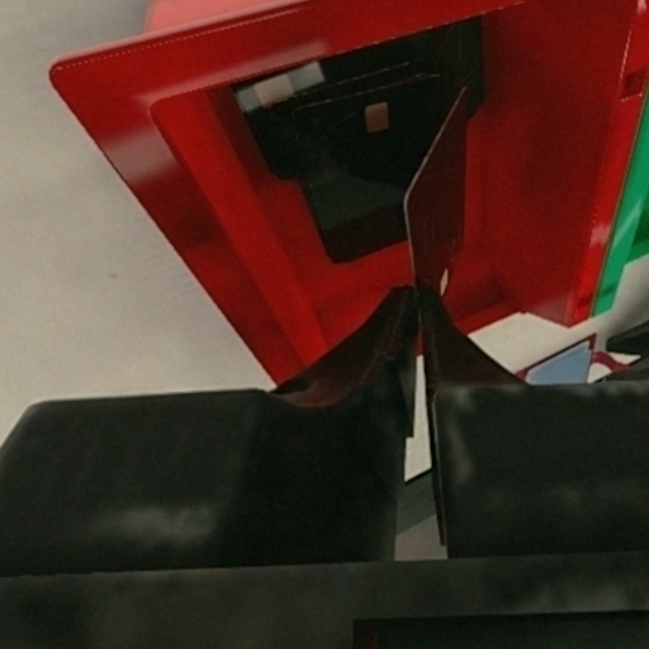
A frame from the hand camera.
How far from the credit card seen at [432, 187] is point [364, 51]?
0.053 m
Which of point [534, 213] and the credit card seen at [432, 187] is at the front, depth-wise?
the credit card seen at [432, 187]
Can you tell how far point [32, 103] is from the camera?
0.142 m
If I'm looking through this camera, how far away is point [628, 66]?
0.082 m
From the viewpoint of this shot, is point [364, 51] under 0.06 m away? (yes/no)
no
